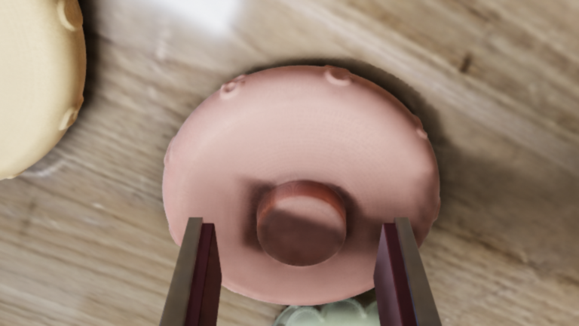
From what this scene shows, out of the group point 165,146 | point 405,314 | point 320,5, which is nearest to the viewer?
point 405,314

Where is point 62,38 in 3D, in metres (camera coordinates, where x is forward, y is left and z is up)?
(0.127, 0.057, 0.031)

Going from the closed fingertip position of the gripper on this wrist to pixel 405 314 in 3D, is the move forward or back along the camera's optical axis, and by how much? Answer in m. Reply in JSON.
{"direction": "back", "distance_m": 0.028}

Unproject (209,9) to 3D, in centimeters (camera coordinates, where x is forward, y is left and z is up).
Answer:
(13.8, 2.2, 4.2)

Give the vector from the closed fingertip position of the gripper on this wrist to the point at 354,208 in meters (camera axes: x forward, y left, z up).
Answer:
(0.015, -0.017, 0.010)

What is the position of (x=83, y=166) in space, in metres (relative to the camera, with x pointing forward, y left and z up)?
(0.164, 0.067, -0.001)

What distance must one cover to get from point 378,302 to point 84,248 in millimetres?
108

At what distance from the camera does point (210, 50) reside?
0.144 meters

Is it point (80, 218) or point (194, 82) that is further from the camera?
point (80, 218)

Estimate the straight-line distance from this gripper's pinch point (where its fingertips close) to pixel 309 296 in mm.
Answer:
41

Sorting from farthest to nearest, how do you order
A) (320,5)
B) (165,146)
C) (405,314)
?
1. (165,146)
2. (320,5)
3. (405,314)

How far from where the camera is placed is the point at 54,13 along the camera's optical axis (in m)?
0.124

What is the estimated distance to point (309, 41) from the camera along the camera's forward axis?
14.2 cm

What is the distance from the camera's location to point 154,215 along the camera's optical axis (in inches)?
6.86

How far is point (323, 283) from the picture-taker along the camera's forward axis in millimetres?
166

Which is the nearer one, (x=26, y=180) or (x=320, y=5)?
(x=320, y=5)

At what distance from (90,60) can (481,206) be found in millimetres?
133

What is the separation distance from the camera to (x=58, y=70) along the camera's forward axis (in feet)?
0.426

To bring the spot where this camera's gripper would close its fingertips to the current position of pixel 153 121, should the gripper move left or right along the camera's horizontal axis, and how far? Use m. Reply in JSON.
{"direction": "left", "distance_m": 0.044}

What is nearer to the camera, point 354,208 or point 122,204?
point 354,208

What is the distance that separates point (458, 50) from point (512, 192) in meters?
0.055

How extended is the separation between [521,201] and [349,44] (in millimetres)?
82

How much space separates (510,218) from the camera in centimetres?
17.5

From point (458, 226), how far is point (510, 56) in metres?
0.061

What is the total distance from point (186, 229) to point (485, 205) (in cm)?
10.4

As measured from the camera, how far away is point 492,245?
0.181 meters

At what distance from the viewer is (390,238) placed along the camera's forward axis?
123 millimetres
